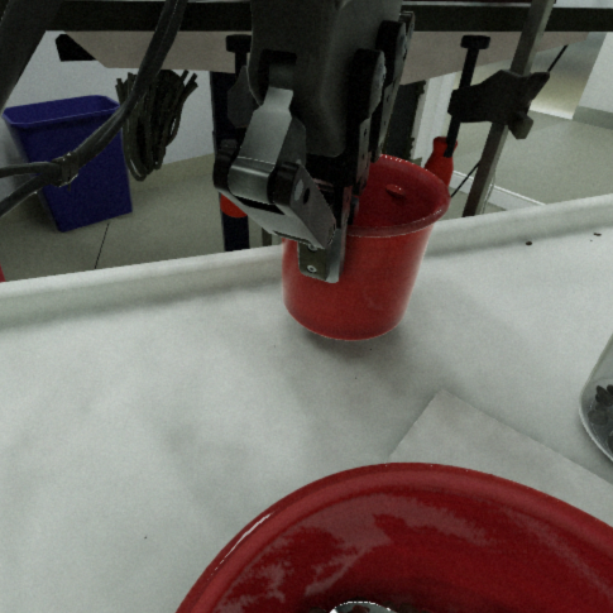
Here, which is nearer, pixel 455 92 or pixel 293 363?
pixel 293 363

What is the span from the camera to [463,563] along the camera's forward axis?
153mm

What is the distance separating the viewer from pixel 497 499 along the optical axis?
0.143 m

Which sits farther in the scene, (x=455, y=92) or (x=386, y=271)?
(x=455, y=92)

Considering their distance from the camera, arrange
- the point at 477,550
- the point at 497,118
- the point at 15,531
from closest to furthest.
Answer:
the point at 477,550 → the point at 15,531 → the point at 497,118

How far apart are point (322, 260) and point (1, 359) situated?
20.3 cm

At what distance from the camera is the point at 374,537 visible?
0.149m

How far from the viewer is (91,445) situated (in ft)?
0.683

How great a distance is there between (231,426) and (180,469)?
0.108 ft

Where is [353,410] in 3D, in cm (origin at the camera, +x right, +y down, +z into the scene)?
(2.4, 5.5, 23.6)

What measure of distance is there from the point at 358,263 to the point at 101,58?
27.6cm

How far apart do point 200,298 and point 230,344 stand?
0.169 ft

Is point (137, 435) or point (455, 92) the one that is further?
point (455, 92)

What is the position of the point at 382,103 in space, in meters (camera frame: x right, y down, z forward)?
(0.027, -0.073, 0.158)

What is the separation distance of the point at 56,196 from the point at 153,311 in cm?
165.8

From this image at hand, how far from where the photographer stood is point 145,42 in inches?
12.91

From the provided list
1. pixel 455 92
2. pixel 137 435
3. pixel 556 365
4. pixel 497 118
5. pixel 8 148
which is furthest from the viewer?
pixel 8 148

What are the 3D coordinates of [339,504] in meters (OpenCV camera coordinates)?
(0.010, 0.062, 0.138)

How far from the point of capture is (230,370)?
0.252 m

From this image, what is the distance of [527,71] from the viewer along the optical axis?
0.332 m

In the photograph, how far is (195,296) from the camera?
0.989ft

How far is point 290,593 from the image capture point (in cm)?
13.8

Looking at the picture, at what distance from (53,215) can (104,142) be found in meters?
1.737
